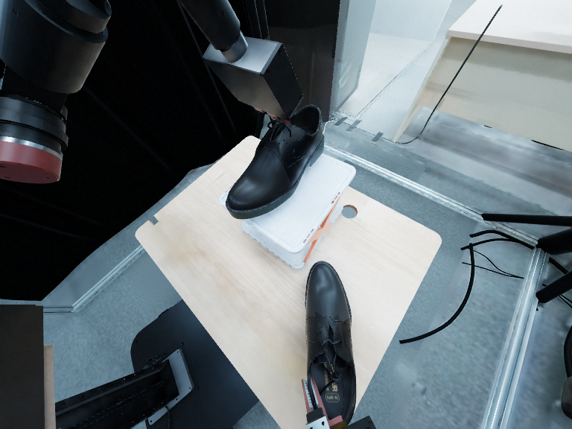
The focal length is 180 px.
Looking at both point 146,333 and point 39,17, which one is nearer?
point 39,17

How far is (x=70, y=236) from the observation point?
1.269 meters

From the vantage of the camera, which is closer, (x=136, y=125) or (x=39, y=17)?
(x=39, y=17)

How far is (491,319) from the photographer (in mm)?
964

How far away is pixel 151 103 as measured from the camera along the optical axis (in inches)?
46.82

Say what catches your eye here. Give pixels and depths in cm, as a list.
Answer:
- black shoe (275, 180): 33.4 cm

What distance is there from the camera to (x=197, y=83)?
1.262 m

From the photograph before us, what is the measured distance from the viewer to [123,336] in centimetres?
115.0

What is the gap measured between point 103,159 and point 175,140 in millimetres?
474

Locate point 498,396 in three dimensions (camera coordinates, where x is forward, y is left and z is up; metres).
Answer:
(0.798, -0.957, -0.819)

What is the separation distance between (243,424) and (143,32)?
2099mm

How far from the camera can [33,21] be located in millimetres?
151

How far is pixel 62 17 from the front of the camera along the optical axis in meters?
0.152

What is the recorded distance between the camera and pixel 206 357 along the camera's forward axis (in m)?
0.790

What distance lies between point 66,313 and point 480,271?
2665 millimetres

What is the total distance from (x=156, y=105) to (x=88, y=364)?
67.36 inches

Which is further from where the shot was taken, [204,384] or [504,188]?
[504,188]

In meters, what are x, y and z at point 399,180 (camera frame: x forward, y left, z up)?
(1.367, -0.875, 0.261)
